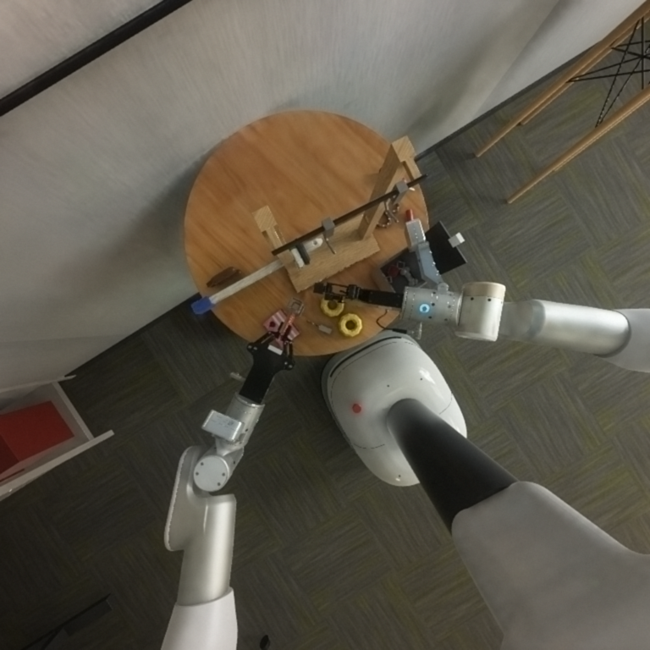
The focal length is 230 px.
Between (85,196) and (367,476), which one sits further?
(367,476)

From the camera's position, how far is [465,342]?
1.344 m

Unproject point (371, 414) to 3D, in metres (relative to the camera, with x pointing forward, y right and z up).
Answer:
(0.879, 0.177, -0.342)

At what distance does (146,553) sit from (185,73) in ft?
7.098

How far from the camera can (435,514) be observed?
4.454ft

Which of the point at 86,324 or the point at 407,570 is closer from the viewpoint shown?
the point at 86,324

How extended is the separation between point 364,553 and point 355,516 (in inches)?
9.07

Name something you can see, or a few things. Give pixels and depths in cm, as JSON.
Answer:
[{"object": "pole", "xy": [207, 301], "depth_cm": 46.7}, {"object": "stand", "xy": [359, 236], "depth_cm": 54.8}]

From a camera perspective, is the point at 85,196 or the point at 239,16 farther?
the point at 85,196

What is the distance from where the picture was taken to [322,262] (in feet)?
1.798

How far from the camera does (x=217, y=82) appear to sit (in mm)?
446

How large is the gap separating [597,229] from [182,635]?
89.13 inches

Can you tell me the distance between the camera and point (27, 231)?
0.494 m

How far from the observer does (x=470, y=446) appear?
52.9 centimetres

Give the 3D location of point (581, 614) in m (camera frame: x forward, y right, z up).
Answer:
(0.226, 0.253, -0.284)

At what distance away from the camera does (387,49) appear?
1.927 feet

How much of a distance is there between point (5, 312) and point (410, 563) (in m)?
2.145

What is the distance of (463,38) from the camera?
69.8cm
